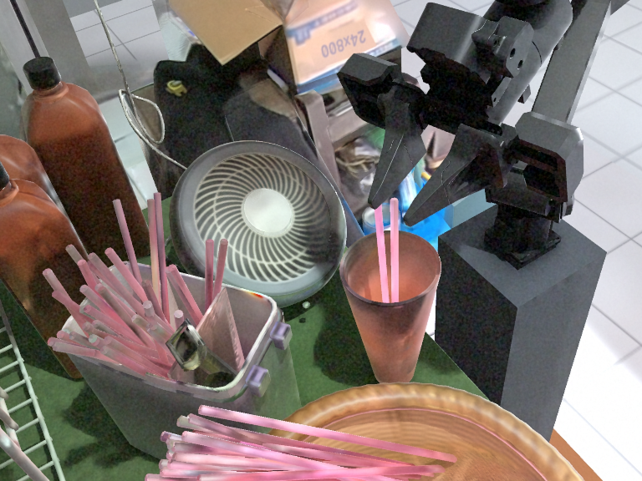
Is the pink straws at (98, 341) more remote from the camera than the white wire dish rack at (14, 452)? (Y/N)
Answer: Y
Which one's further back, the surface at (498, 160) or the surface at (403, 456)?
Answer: the surface at (403, 456)
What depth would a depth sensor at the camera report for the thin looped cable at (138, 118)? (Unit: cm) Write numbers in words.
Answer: ninety-five centimetres
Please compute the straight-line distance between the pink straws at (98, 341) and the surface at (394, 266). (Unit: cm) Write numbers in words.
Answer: twenty-five centimetres
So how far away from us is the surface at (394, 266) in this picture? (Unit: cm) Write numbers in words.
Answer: fifty-seven centimetres
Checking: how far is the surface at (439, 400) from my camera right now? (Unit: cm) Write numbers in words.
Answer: fifty-two centimetres
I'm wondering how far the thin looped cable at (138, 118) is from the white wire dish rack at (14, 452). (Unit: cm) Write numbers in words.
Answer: sixty-five centimetres
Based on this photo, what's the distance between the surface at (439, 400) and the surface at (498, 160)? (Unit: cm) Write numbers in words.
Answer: twenty centimetres
